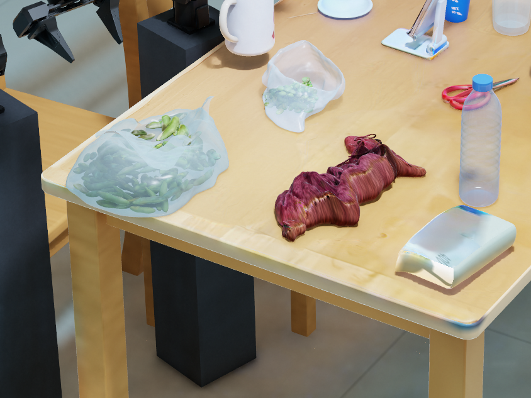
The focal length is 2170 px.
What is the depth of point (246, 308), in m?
4.218
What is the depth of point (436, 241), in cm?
321.3
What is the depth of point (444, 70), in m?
3.768
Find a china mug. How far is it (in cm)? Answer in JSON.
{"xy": [243, 27], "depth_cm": 371.4}
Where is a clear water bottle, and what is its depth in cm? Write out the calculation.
Position in the image: (486, 107)
Edge pixels: (460, 144), (500, 146)
Size in pixels = sqrt((500 - 460)^2 + (146 - 144)^2) = 40 px
Actual size: about 6.2 cm
Depth = focal length * actual size / size in pixels = 2170 * 6.2 / 40 = 336.4 cm
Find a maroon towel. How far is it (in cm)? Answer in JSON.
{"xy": [296, 207], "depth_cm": 333.5}
